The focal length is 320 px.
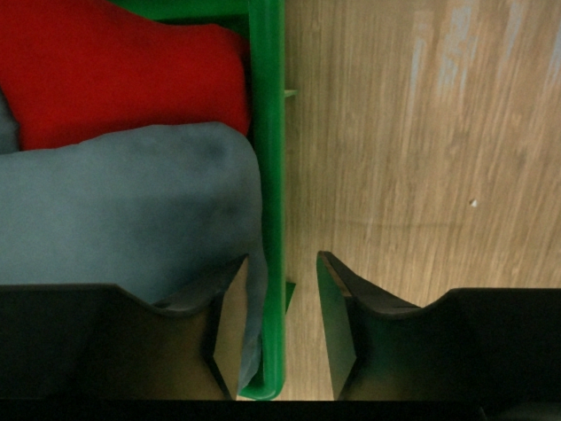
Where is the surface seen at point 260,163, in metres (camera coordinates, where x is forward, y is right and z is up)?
(0.147, -0.009, 0.021)

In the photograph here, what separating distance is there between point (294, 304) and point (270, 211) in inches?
4.85

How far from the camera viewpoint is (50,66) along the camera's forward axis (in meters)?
0.100

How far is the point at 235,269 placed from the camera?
11.3 centimetres

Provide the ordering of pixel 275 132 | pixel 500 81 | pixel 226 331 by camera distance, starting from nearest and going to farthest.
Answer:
1. pixel 226 331
2. pixel 275 132
3. pixel 500 81

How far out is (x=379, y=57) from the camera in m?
0.174

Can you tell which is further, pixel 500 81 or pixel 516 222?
pixel 516 222

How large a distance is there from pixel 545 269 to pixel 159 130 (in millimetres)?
224

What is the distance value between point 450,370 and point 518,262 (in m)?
0.199

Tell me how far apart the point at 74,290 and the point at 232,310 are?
7.2 cm

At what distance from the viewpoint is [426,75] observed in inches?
6.76

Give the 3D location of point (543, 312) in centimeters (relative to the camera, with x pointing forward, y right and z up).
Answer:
(3.4, 2.8, -1.1)

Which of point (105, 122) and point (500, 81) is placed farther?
point (500, 81)

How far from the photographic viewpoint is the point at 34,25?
9.7cm

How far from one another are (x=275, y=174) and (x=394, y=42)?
0.319ft

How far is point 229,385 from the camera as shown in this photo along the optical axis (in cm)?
10.1

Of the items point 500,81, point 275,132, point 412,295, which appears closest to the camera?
point 275,132

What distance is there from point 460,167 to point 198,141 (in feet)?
0.491

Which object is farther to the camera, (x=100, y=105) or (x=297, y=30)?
(x=297, y=30)

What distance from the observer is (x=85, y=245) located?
0.089 meters

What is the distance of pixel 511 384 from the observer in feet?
0.098

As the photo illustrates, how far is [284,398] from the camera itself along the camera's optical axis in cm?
29.7

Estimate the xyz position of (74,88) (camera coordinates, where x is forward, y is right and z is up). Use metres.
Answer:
(0.103, -0.066, 0.039)
